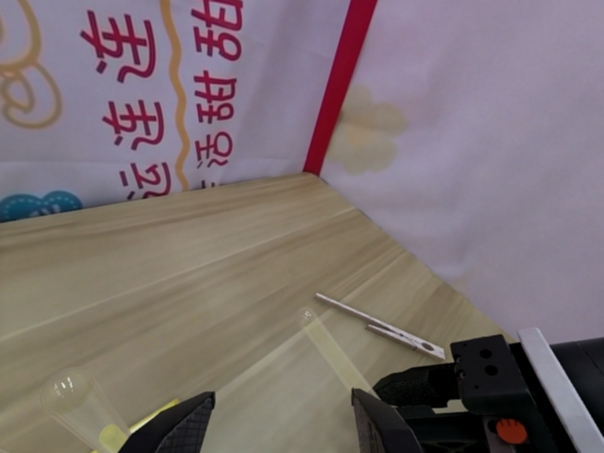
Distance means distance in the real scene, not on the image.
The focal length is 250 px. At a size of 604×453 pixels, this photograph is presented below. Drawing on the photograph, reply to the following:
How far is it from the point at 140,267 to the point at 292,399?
0.744 feet

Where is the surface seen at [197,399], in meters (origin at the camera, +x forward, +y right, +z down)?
(0.074, -0.031, 0.052)

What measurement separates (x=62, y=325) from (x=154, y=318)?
0.075 metres

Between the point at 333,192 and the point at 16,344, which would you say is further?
the point at 333,192

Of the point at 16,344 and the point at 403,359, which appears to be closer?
the point at 16,344

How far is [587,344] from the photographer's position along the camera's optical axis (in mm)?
119

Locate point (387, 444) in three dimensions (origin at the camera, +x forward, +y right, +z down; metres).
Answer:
(0.050, 0.017, 0.044)

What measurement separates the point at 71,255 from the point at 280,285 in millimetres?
245

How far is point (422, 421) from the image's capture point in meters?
0.143

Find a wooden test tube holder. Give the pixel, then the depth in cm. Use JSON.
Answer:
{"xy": [400, 338], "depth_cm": 31.8}

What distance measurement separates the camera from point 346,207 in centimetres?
54.1

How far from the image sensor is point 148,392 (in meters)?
0.214

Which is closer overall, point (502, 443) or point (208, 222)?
point (502, 443)

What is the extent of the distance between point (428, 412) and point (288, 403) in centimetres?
14.4

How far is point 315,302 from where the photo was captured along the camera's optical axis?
334mm

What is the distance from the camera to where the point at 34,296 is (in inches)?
9.50

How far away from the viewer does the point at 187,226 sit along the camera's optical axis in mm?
366

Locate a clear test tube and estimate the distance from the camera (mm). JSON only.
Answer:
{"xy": [322, 345], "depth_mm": 161}

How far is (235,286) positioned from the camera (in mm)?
315
